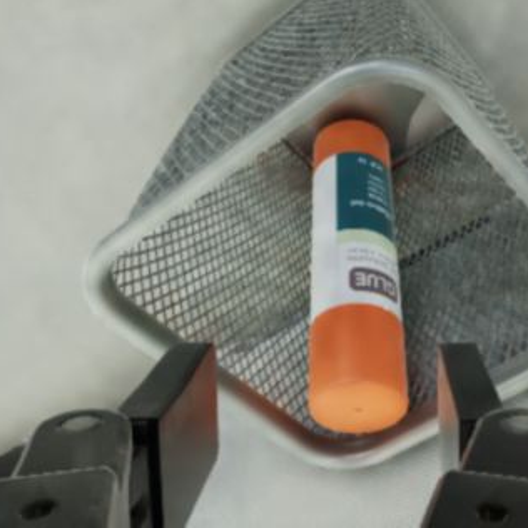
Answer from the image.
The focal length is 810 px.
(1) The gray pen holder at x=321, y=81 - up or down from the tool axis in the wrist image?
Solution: Up
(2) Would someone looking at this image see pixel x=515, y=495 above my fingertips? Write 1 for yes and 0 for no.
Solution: 0
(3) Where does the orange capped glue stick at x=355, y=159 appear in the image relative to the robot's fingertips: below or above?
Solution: Above
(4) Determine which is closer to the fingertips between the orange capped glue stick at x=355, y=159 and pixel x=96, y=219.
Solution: The orange capped glue stick at x=355, y=159
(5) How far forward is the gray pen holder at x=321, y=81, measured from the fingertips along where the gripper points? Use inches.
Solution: 0.5 in
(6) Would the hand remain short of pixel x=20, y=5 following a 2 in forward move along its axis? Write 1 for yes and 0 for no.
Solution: 1
